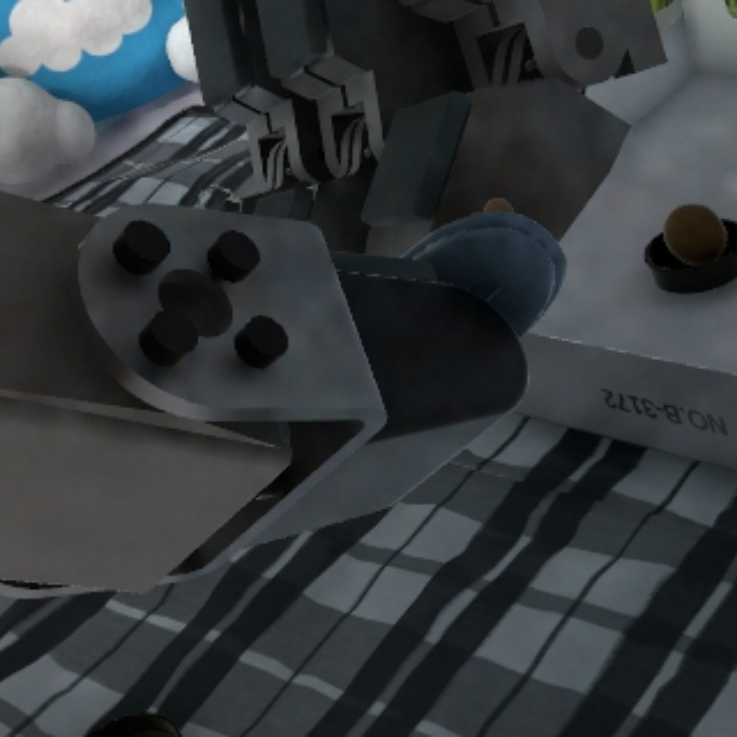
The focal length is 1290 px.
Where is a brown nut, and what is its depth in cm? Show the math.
Pixel: (703, 226)
Edges: (675, 255), (715, 214)
Apparent size = sqrt((715 - 675)**2 + (255 - 214)**2) = 57 px
Real size ~ 1.8 cm
Distance = focal length * real size / apparent size = 1290 * 1.8 / 57 = 40.7 cm
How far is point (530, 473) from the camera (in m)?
0.354
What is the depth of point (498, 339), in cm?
13.2
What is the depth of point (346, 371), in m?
0.107
